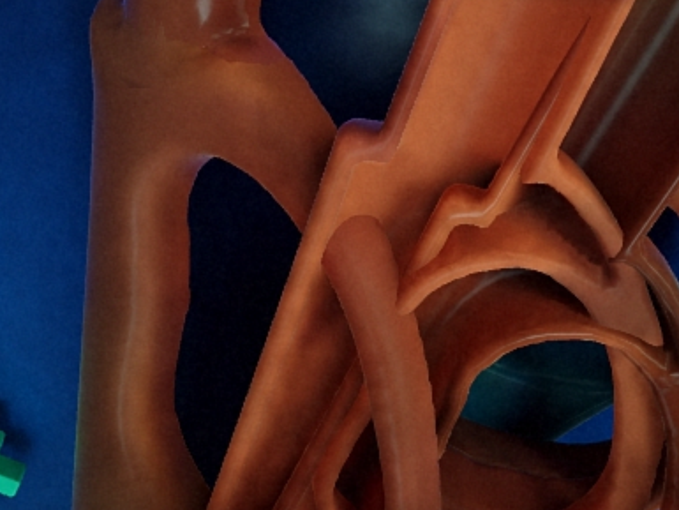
Input: What's the camera depth reading for the spot at pixel 73,189? Round it. Spell it out.
Output: Five inches.
Input: depth of the orange shell @ 584,454
Round it. Spell it out.
Output: Five inches.
Input: Please verify whether the lens is less than 2 inches from the spot at pixel 588,315.
Output: No.
Input: Where along the depth axis is the spot at pixel 621,352, counting from the camera? Round it. Spell it out.
Output: Three inches.
Input: Determine whether the spot at pixel 441,18 is positioned at a distance of less than 4.7 inches from the camera.
Output: Yes.
Input: From the camera, how far is the spot at pixel 106,242? Round it. Spell it out.
Output: Four inches.
Input: Between the orange shell @ 584,454 and the spot at pixel 223,350, how far is it? Round it. Spell it out.
Output: Two inches.
